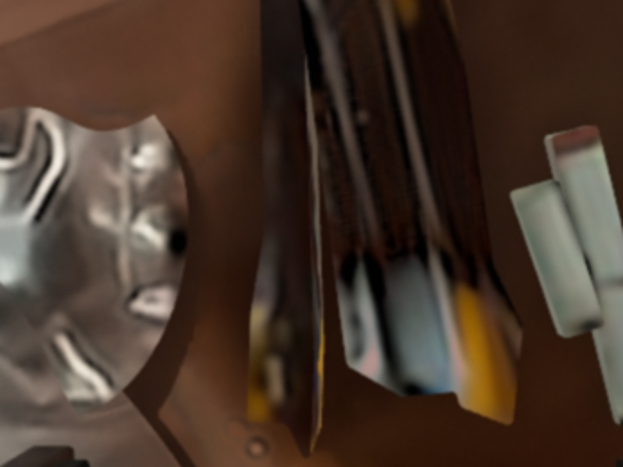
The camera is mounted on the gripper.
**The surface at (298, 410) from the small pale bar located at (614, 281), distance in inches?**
2.4

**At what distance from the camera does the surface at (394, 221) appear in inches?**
4.3

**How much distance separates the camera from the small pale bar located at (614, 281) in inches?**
4.5

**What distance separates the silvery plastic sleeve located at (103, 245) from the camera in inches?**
4.9

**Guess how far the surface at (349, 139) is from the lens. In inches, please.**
4.3

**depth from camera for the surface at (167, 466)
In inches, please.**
5.0

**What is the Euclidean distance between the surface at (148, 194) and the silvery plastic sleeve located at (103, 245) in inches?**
0.5

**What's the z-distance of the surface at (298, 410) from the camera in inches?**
4.4

